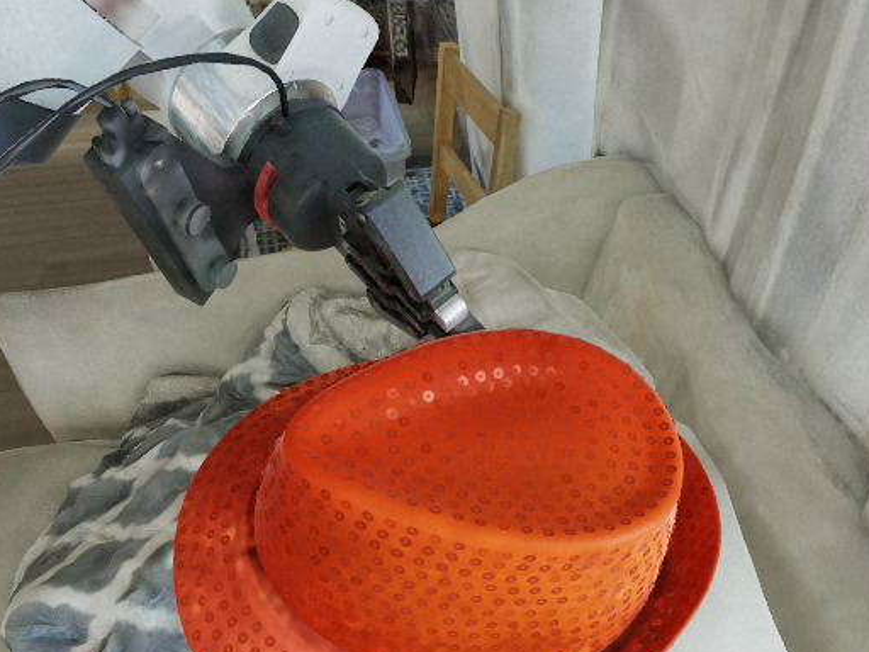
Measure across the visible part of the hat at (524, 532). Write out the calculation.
Real span ≈ 26.2 cm
Edges: (187, 638), (707, 475)
Span in pixels = √((707 − 187)² + (638 − 475)²) = 545 px
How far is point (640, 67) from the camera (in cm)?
86.8
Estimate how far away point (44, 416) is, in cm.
102.5
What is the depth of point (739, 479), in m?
0.665
